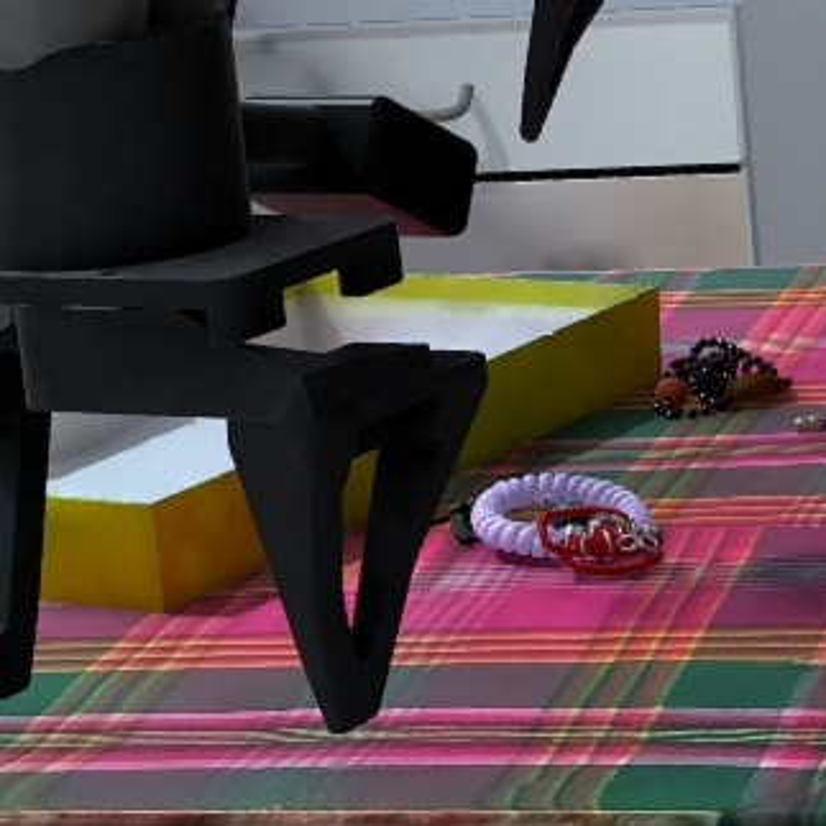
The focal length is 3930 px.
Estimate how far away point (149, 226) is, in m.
0.789
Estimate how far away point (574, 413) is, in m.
1.332
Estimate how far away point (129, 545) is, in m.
1.144
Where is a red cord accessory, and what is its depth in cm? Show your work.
Location: (612, 540)
Endpoints: (540, 540), (657, 540)
Size in the image = 657 - 540 = 117 px
Actual size ≈ 3.4 cm
Depth = focal length · actual size / size in the image = 3930 · 3.4 / 117 = 114.2 cm
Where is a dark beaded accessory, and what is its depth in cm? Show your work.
Location: (712, 382)
Endpoints: (654, 389), (764, 362)
Size in the image = √((764 - 654)² + (389 - 362)²) = 113 px
Actual size ≈ 3.8 cm
Depth = focal length · actual size / size in the image = 3930 · 3.8 / 113 = 132.2 cm
